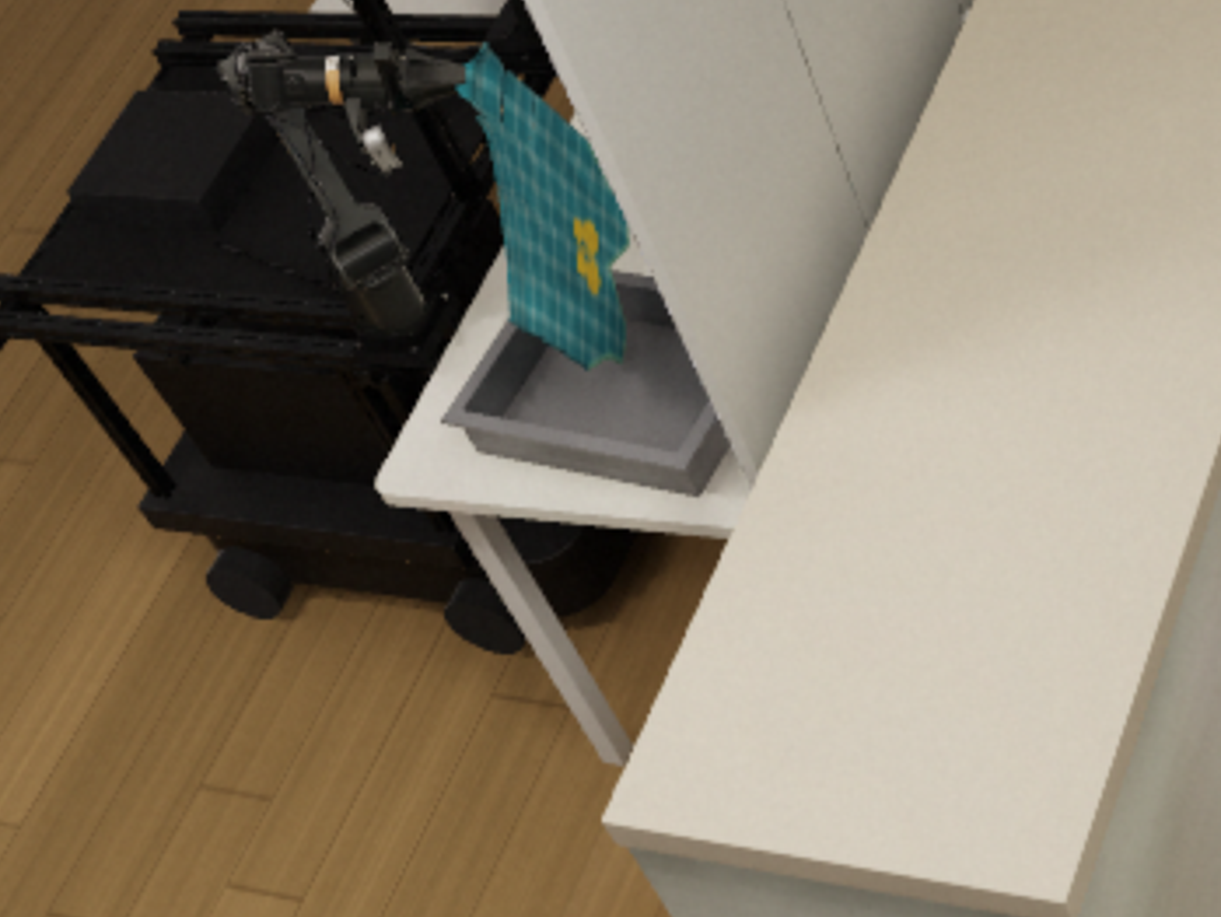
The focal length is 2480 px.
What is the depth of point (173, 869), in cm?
401.8
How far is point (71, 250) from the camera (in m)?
3.837
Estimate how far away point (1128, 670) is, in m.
2.517
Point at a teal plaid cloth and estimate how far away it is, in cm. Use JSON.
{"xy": [575, 197], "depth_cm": 318.6}
